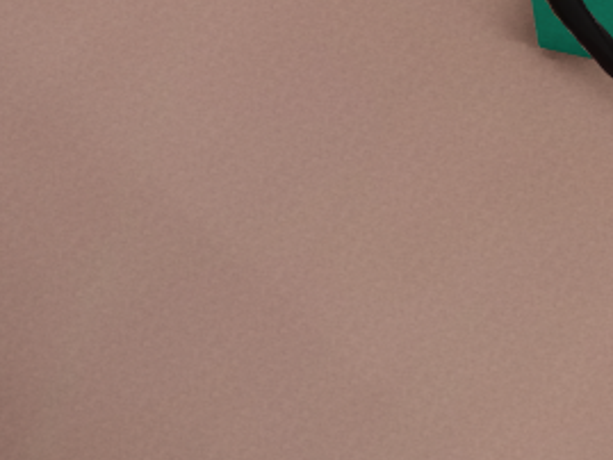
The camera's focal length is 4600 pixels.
depth of the spot at (119, 60)
a. 3.16 m
b. 2.23 m
c. 1.58 m
c.
I want to know how far the spot at (119, 60) is from the spot at (593, 99).
a. 0.08 m
b. 0.03 m
c. 0.36 m
d. 0.16 m
d.
Find the distance between the spot at (315, 119) and the camera.
a. 3.17 m
b. 1.55 m
c. 13.24 m
d. 6.48 m
b.
